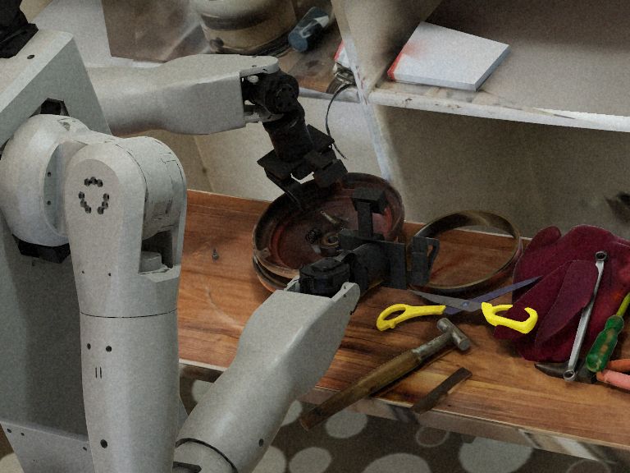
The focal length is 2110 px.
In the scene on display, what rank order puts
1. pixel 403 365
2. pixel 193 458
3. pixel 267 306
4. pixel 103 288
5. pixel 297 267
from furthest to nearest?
pixel 297 267, pixel 403 365, pixel 267 306, pixel 193 458, pixel 103 288

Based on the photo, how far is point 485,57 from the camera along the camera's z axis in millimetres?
3070

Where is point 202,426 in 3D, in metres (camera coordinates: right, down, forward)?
(-0.138, 0.233, 2.589)

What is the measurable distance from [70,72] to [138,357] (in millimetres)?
365

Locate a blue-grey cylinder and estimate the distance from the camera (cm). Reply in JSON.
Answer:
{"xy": [308, 29], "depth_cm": 324.4}

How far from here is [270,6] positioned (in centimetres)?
322.2

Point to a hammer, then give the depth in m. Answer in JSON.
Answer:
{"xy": [378, 378], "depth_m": 2.928}

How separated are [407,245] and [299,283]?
1.246 ft

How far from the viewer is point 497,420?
2834 mm

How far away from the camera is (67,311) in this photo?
2.584 m

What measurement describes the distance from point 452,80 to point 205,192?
56.7cm

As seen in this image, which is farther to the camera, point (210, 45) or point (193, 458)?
point (210, 45)

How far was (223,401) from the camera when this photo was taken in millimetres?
2609

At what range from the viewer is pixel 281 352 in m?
2.664

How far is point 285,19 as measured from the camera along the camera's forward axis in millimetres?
3262

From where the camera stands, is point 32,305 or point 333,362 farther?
point 333,362

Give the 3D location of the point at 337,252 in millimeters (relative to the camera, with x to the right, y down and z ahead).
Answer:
(30, 21, 2830)

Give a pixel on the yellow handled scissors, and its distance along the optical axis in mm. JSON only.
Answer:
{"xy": [447, 308], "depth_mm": 3011}

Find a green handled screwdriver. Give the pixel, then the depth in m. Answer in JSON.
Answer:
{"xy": [596, 360], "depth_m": 2.812}

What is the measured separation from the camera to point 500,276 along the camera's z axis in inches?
119.90

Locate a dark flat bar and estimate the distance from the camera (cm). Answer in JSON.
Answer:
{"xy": [462, 377], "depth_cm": 290.9}

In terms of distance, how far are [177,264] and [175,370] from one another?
0.123 m

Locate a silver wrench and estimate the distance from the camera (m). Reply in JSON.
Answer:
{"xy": [582, 320], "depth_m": 2.891}
